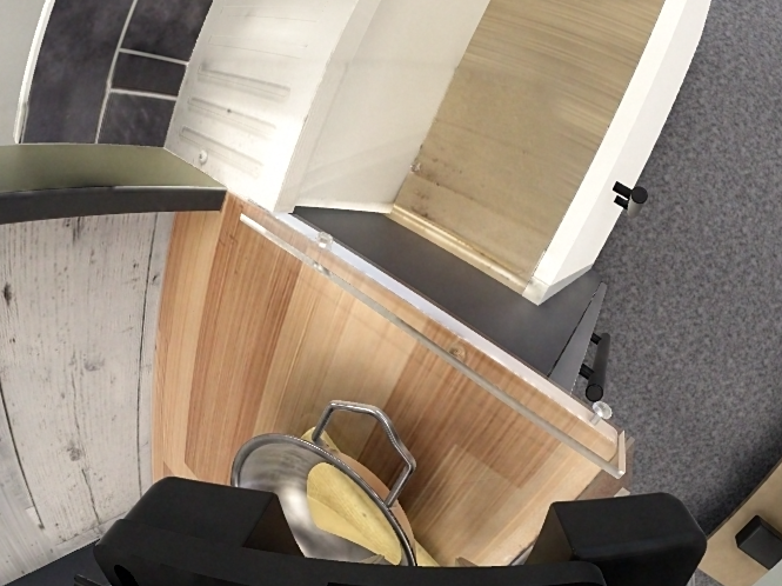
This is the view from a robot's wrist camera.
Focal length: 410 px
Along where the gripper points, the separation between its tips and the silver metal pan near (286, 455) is 1.3 in.
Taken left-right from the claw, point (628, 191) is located 5.6 in to the right.
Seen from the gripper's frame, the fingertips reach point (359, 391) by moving 1.1 in to the left, 2.2 in up and 1.6 in forward.
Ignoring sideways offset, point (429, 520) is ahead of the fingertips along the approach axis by 0.8 in.
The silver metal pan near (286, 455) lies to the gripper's left.
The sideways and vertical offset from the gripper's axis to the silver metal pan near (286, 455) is 2.3 in to the left and 1.0 in up.
